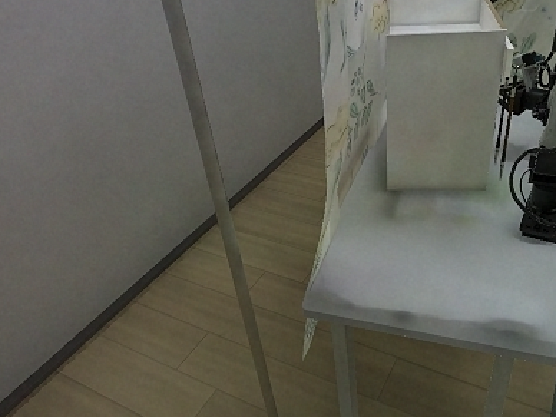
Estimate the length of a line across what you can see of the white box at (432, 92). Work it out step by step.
Real size: about 24.1 cm
Endpoints: (387, 93), (498, 92)
Size in the image = sqrt((498 - 387)^2 + (93 - 92)^2) = 111 px
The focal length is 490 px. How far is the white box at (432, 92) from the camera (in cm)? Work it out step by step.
Distance = focal length * real size / size in the image = 490 * 24.1 / 111 = 106.4 cm
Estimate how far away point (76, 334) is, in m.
1.782
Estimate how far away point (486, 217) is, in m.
1.115
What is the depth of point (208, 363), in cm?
171.0
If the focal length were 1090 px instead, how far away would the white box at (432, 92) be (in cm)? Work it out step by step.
Distance = focal length * real size / size in the image = 1090 * 24.1 / 111 = 236.7 cm
